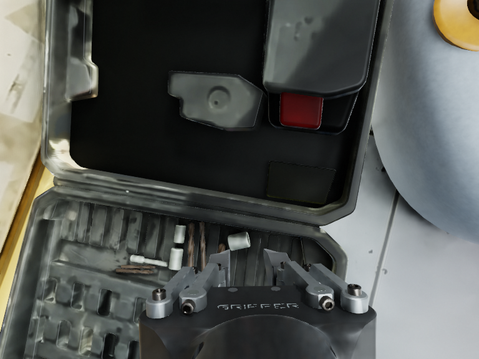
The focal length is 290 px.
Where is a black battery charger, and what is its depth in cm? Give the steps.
Position in the image: (325, 86)
Endpoints: (264, 59), (368, 69)
Size in the image = sqrt((368 - 264)^2 + (69 - 59)^2) = 104 px
True size ≈ 7.4 cm
Depth = focal length * true size / size in the image = 290 * 7.4 / 104 = 20.6 cm
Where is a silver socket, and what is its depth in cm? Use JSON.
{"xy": [238, 238], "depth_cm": 25.6}
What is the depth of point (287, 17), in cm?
21.1
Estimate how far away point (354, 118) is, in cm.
24.9
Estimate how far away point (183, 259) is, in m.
0.275
